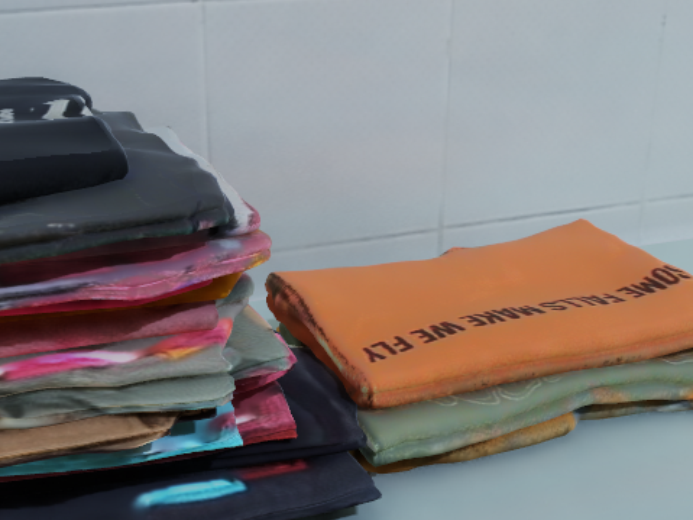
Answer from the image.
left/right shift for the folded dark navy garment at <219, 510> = Left: 0.033 m
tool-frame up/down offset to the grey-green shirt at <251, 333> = Up: 0.005 m
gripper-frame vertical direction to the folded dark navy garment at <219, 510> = Down
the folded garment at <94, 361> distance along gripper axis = 0.240 m
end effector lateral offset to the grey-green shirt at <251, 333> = Left: 0.018 m
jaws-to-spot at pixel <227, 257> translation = Left: 0.028 m, up: 0.047 m and forward: 0.240 m
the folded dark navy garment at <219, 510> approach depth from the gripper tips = 0.255 m
